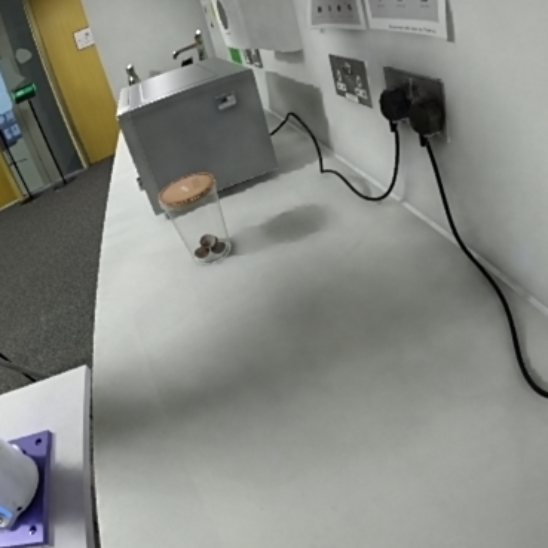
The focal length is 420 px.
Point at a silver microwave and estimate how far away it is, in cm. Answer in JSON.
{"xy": [220, 118], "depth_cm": 84.2}
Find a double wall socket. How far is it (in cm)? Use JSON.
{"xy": [426, 85], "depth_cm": 52.5}
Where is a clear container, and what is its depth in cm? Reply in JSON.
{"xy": [208, 239], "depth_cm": 68.4}
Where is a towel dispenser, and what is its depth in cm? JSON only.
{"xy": [247, 6], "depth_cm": 80.5}
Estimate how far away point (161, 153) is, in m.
0.823
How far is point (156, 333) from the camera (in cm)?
58.9
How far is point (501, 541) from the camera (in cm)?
26.1
